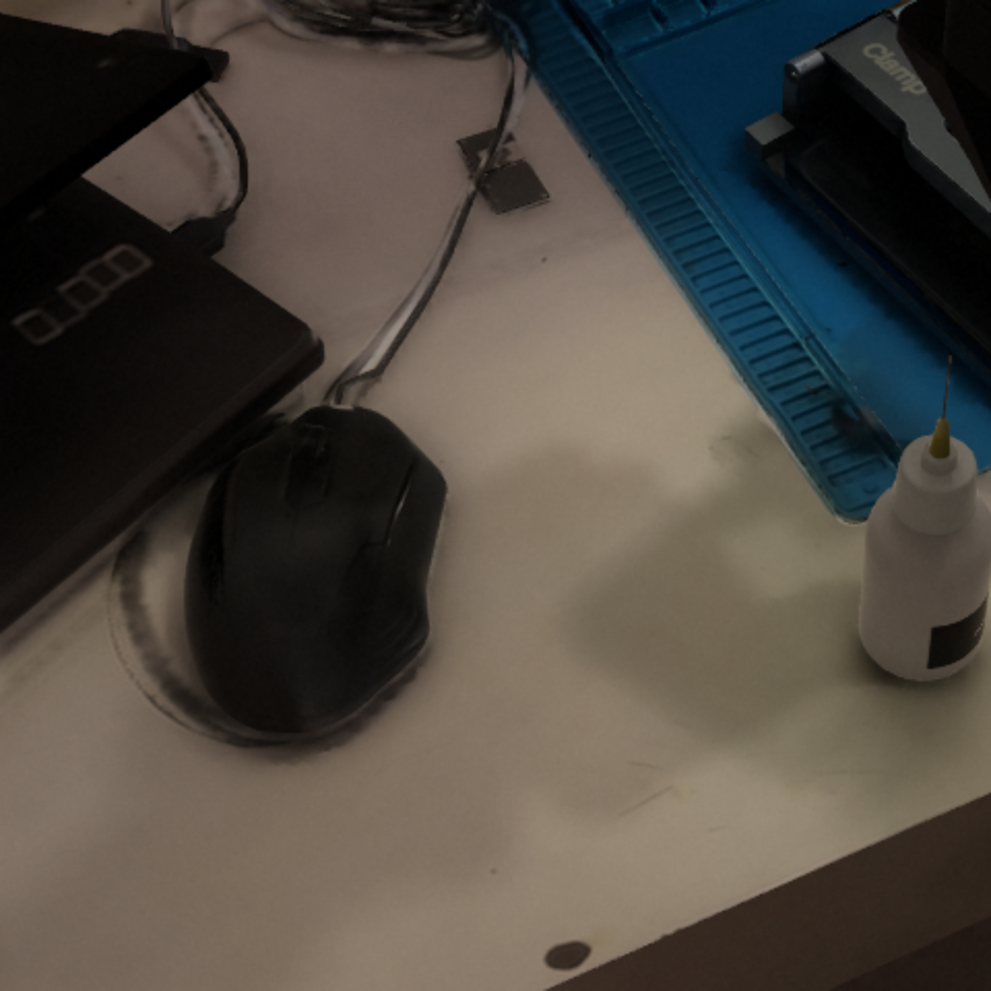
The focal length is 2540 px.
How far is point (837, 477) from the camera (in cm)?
76.9
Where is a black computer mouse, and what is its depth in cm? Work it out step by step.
Location: (352, 513)
Endpoints: (187, 552), (427, 583)
Apparent span = √((427 - 187)² + (583 - 552)²) = 242 px
Physical span ≈ 6.9 cm
Depth = focal length · physical span / apparent span = 2540 · 6.9 / 242 = 72.4 cm
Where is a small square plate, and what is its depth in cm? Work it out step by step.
Location: (515, 193)
Endpoints: (487, 195), (538, 178)
Apparent span = √((538 - 487)² + (195 - 178)²) = 54 px
Physical span ≈ 1.8 cm
Depth = focal length · physical span / apparent span = 2540 · 1.8 / 54 = 84.7 cm
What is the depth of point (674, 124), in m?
0.862
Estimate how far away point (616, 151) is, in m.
0.855
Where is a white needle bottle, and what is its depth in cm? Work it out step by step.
Location: (942, 612)
Endpoints: (862, 578), (988, 593)
Apparent span = √((988 - 862)² + (593 - 578)²) = 127 px
Physical span ≈ 3.5 cm
Depth = focal length · physical span / apparent span = 2540 · 3.5 / 127 = 70.0 cm
